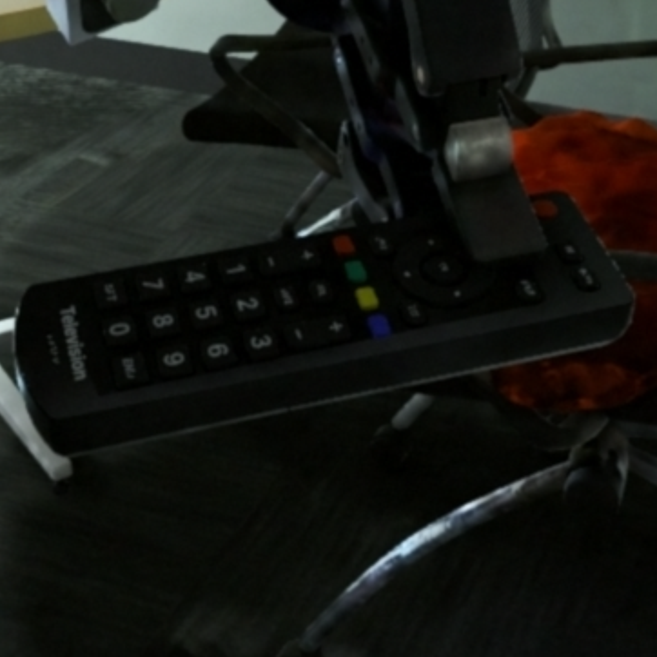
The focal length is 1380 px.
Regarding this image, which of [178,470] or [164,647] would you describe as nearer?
[164,647]

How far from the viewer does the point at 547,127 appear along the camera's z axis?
1.601 m

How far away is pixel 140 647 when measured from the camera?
5.427ft

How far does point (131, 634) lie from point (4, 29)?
729mm

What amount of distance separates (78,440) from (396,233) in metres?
0.105

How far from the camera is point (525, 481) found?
1346 millimetres

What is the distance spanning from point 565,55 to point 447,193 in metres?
1.285

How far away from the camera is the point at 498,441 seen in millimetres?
1979

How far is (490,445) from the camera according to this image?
1.973m

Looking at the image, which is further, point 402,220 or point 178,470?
point 178,470

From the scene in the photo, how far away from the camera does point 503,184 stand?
1.245 ft

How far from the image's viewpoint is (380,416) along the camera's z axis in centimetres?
204.0

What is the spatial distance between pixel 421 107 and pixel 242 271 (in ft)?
0.228

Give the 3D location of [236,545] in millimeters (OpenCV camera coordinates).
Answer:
(-119, 282, 1804)

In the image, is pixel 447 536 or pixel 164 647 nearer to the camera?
pixel 447 536

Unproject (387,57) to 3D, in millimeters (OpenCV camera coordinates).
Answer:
(17, -78, 394)

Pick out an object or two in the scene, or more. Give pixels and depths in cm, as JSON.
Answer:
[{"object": "remote control", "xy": [374, 320], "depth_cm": 35.5}]

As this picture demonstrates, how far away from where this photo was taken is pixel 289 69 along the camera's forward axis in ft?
6.581
